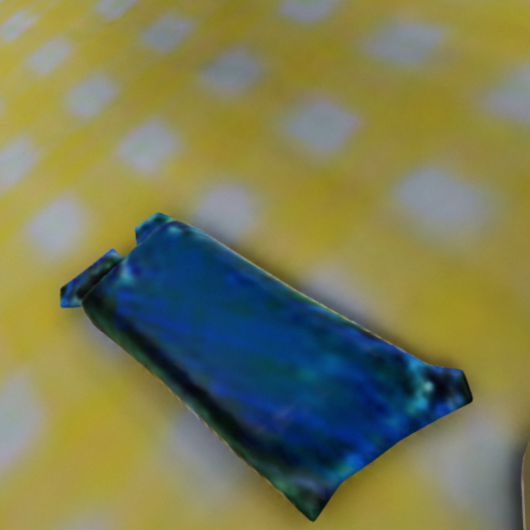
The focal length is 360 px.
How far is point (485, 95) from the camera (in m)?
0.13
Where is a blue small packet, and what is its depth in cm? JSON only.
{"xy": [286, 425], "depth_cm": 8.6}
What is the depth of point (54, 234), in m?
0.15
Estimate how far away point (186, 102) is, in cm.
16.8
